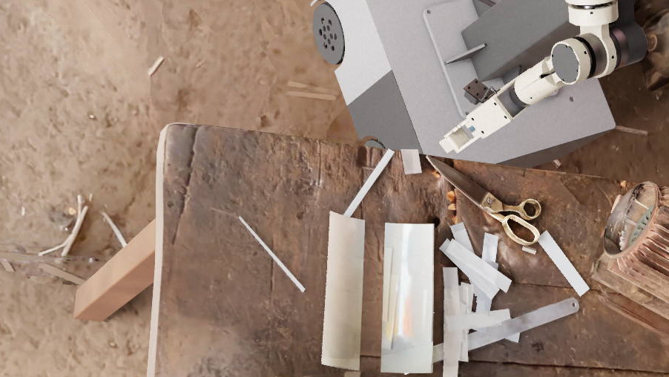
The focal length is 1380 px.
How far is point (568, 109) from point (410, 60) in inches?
15.24

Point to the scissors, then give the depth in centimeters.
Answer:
(470, 191), 216.2 centimeters

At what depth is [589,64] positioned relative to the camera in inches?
68.59

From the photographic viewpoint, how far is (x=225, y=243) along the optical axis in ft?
6.533

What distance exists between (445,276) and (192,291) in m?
0.403

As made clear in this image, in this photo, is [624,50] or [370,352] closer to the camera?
[624,50]

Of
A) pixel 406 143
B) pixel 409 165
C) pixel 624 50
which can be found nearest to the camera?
pixel 624 50

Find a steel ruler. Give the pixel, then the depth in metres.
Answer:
(526, 322), 2.146 metres

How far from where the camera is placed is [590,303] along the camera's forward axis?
220.3cm

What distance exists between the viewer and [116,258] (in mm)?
2509

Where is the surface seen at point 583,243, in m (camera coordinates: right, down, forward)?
(0.404, 0.089, 2.229)

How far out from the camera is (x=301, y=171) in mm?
2069

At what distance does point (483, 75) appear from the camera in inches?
114.52

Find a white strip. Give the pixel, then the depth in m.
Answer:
[504,286], 2.145 m

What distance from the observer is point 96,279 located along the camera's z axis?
263.9cm

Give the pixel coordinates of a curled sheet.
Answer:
(401, 276)

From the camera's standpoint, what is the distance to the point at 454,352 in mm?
2080

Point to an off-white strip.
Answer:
(472, 322)

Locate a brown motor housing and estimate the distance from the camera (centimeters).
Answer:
(646,237), 211.0 centimeters

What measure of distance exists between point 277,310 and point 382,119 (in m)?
1.029

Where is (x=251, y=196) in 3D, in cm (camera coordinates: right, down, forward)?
(-12.2, 1.1, 202.7)

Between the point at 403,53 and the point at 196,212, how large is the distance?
101.5 cm

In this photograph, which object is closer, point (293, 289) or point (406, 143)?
point (293, 289)
